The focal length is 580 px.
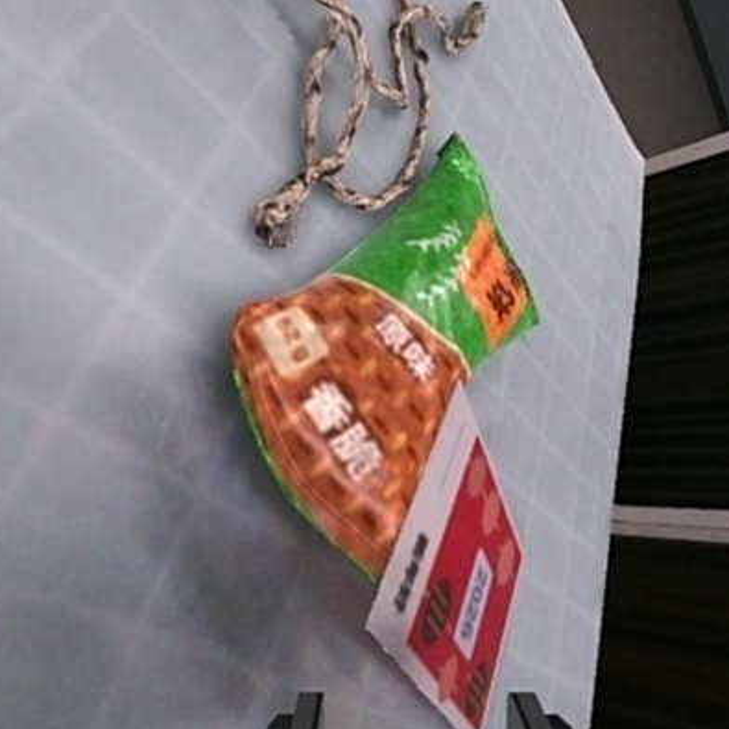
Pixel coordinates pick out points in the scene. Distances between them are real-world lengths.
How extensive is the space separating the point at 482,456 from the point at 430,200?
0.362 feet

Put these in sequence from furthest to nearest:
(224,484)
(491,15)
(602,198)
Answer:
(602,198) → (491,15) → (224,484)

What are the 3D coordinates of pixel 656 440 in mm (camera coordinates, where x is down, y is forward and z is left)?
(99, 760, -383)

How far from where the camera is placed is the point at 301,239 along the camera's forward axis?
0.720ft

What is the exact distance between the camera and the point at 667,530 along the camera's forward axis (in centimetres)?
76.2

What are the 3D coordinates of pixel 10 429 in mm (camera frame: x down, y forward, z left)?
(15, 141, 85)

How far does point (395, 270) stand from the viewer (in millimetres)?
206

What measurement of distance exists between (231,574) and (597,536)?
27.8cm

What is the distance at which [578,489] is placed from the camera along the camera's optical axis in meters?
0.364

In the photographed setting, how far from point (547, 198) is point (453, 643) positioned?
291 millimetres

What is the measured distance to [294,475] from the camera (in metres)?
0.168

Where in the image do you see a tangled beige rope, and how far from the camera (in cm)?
[366, 76], 20.9 cm

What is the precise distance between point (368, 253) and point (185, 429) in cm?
9.3

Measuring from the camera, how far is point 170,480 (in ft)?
0.555

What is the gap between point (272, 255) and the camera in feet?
0.682

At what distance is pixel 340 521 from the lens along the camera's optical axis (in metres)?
0.170

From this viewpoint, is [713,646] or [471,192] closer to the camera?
[471,192]

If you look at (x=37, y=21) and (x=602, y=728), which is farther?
(x=602, y=728)

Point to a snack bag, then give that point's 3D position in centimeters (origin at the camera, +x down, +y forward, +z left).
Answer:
(344,464), at (2.9, 17.1, 0.6)
